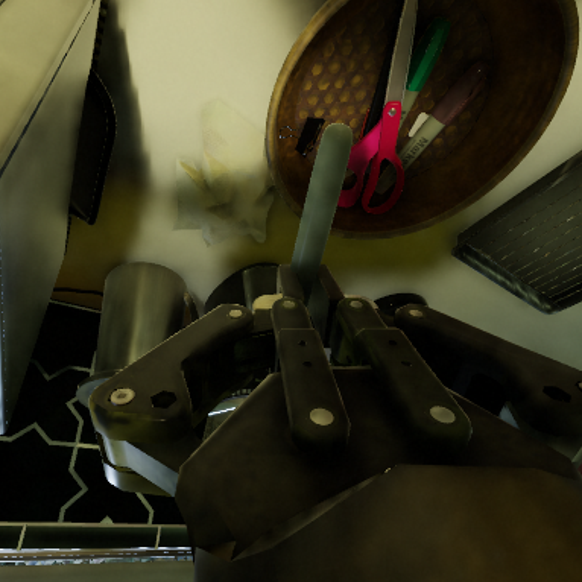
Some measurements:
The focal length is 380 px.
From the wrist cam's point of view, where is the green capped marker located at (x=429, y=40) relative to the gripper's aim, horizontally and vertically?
right: 5.2 in, up: 4.5 in

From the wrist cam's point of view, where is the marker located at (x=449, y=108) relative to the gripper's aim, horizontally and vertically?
right: 6.7 in, up: 2.6 in

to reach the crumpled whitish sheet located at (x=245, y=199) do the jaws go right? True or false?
false

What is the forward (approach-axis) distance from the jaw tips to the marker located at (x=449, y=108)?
9.0 in

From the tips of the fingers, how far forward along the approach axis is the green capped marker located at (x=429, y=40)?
8.3 in

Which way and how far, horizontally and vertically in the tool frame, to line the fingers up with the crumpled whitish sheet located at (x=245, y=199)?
left: 0.6 in, down: 1.1 in

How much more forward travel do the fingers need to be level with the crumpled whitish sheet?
11.6 in

